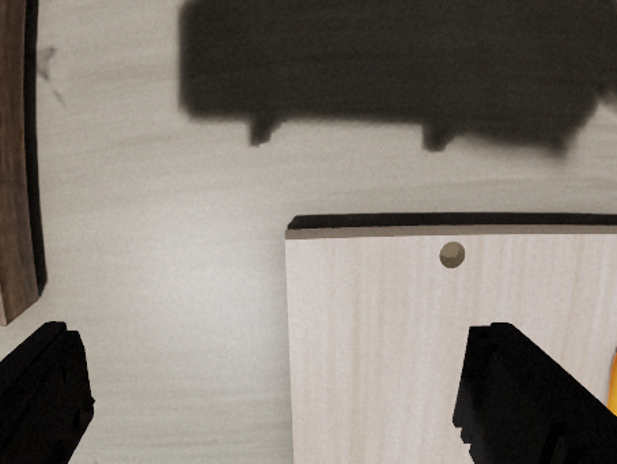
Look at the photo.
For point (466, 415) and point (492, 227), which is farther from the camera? point (492, 227)
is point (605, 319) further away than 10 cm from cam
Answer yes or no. yes
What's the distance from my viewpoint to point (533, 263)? 16.4 cm
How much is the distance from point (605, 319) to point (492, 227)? 6.5 cm
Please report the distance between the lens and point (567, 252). 16.4 cm
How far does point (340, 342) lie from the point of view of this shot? 16.7 cm
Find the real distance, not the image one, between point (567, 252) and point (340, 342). 9.2 cm
